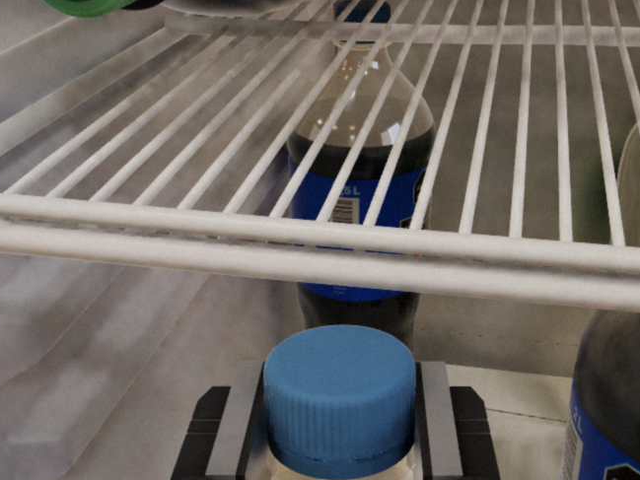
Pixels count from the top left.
<question>does the camera sit more than 44 centimetres from pixel [16, 246]</question>
<answer>no</answer>
<question>What's the camera's distance to pixel [342, 454]? No need to be exact. Don't use digits.</question>
<answer>fifteen centimetres</answer>
<question>From the camera's point of view, how much farther is pixel [362, 215] than pixel [367, 124]? No need to be exact. Don't use digits.</question>
<answer>twenty-three centimetres</answer>
<question>How far from the camera would you say pixel [630, 299] is? No need to be exact. Don't use digits.</question>
<answer>fifteen centimetres</answer>
<question>Camera-to-pixel [631, 283] range? No need to be exact. Don't use digits.</question>
<answer>fifteen centimetres</answer>
<question>Let me know whether pixel [279, 7] is farther from the camera than 14 centimetres.</question>
<answer>yes</answer>
